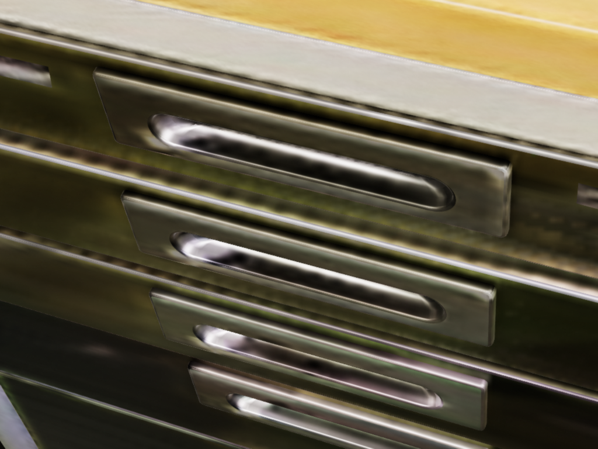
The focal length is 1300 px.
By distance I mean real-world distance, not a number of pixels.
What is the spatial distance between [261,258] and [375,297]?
0.066 meters

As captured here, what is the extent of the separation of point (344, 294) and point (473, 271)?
84 mm

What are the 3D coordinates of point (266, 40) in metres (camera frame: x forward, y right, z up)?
(0.553, -0.014, 0.078)

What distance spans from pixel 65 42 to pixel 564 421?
13.02 inches

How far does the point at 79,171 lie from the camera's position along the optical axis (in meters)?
0.686

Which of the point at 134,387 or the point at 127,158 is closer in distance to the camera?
the point at 127,158

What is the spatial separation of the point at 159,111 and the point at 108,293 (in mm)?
200

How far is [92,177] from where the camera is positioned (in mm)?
686

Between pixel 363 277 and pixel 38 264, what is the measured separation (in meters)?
0.232

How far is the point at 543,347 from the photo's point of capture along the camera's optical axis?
2.152 feet

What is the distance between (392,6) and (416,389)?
0.982 ft

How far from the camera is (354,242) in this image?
0.642 meters

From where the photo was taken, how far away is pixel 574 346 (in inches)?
25.36

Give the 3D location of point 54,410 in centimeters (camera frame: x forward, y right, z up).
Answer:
(101.3, -19.0, -14.4)

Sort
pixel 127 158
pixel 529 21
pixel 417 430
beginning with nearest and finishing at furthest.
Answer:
1. pixel 529 21
2. pixel 127 158
3. pixel 417 430

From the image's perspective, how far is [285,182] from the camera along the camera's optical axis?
0.626 m

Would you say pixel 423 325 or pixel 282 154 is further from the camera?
pixel 423 325

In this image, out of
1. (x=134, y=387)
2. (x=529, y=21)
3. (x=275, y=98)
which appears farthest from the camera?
(x=134, y=387)

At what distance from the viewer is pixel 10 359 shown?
964 mm

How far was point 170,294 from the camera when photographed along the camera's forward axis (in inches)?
29.61

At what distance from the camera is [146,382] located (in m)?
0.902

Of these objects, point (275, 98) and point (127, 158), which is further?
point (127, 158)

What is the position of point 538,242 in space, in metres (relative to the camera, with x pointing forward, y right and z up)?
(0.598, 0.110, -0.008)
